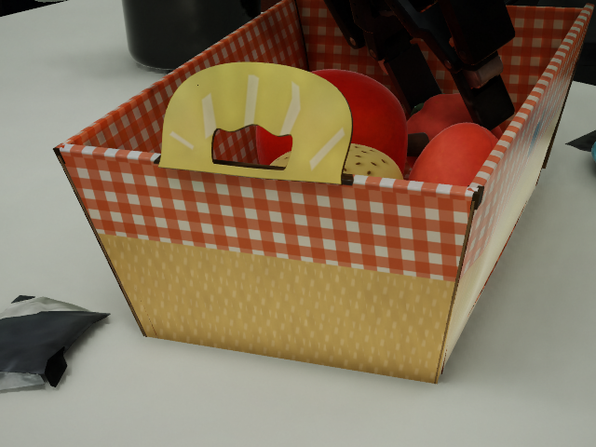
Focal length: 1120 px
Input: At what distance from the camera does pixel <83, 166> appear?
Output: ~46.0 cm
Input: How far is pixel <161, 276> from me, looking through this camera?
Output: ~48.3 cm
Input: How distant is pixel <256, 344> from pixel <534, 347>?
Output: ~12.0 cm
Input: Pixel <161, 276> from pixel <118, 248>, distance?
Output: ~2.2 cm
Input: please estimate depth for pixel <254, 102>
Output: ~43.1 cm
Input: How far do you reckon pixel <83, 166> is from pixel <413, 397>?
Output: ~16.4 cm
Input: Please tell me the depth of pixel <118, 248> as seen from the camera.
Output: ~48.2 cm
